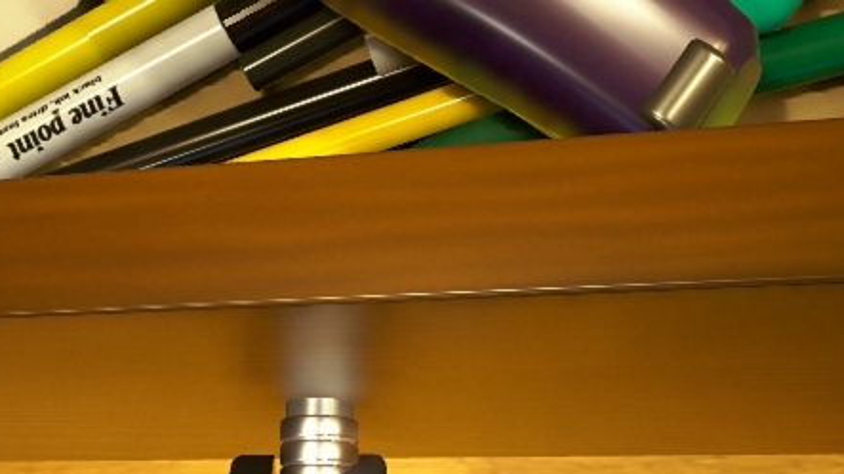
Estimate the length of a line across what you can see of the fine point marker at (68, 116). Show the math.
Actual size ≈ 1.2 cm
Endpoints: (54, 91), (82, 142)
Size in the image = sqrt((82 - 54)^2 + (142 - 91)^2) = 58 px
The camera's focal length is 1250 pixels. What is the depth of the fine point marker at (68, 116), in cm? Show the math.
Distance from the camera = focal length * actual size / size in the image = 1250 * 1.2 / 58 = 25.9 cm
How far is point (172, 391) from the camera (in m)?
0.183
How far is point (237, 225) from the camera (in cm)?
13.5
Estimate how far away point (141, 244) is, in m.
0.137
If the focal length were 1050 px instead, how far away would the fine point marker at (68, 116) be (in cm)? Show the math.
Distance from the camera = focal length * actual size / size in the image = 1050 * 1.2 / 58 = 21.7 cm
